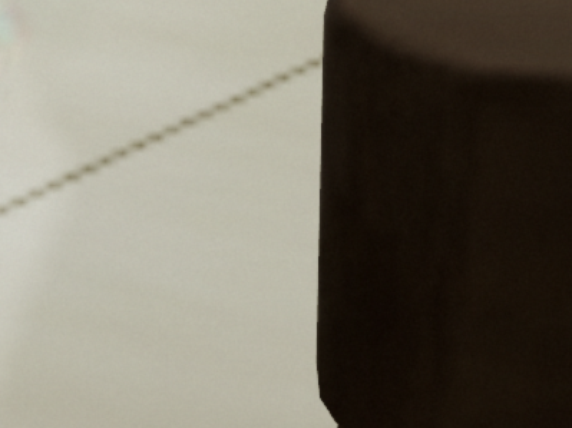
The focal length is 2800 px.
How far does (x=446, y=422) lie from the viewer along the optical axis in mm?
422

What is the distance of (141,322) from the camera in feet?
3.88

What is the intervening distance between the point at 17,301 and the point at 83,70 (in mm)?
199

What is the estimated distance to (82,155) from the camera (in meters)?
1.30

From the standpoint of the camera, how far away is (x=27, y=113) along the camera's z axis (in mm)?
1328

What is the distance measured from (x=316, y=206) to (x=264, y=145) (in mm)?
58

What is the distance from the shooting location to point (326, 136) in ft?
1.36

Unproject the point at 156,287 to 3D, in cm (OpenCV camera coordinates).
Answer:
(-5.6, 3.2, 120.6)

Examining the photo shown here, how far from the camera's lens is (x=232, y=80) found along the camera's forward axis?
4.450 ft

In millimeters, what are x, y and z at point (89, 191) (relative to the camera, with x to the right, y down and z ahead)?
(-89, -10, 1271)

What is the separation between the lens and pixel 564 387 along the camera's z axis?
416 millimetres

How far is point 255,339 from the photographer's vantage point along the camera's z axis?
1.17 m

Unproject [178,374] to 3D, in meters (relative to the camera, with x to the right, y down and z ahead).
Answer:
(-0.044, 0.066, 1.153)

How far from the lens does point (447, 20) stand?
401mm
